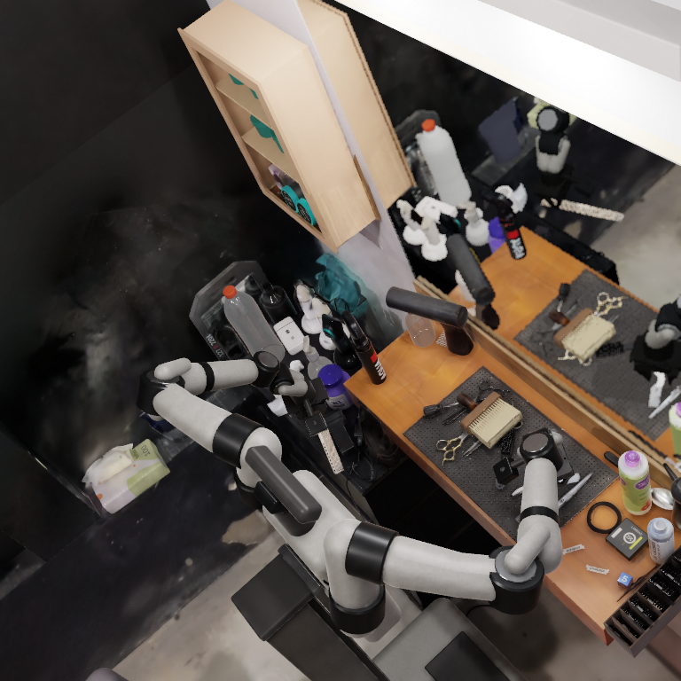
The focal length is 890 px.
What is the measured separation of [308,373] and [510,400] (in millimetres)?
666

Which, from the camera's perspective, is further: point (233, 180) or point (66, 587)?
point (66, 587)

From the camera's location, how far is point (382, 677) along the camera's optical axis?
2006 mm

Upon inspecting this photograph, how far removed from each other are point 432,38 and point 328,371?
3.658 feet

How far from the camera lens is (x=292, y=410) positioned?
6.736 ft

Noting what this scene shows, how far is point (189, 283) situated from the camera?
2474mm

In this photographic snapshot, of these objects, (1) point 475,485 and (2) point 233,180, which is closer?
(1) point 475,485

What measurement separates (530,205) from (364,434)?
93.1 centimetres

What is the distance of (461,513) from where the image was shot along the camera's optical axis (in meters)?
2.561

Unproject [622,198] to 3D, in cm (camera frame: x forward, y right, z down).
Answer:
(116.7, 37.2, -18.7)

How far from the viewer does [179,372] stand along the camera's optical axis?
1.743 meters

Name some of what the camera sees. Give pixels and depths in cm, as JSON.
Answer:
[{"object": "clear water bottle", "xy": [255, 337], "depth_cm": 241.9}, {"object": "small dark box", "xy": [620, 540], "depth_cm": 172.7}, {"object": "white rounded box", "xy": [294, 333], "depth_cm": 253.7}, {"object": "dark compartment rack", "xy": [630, 634], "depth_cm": 159.6}, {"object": "white green tissue pack", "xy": [140, 473], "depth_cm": 257.7}]

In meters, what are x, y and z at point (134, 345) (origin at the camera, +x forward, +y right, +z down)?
(2.472, -0.574, 0.014)

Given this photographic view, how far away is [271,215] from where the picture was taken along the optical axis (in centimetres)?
252.4

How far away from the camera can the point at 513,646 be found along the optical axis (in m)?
2.645

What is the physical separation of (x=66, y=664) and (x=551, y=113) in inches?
96.70

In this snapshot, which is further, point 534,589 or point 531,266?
point 531,266

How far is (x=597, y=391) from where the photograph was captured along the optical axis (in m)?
1.743
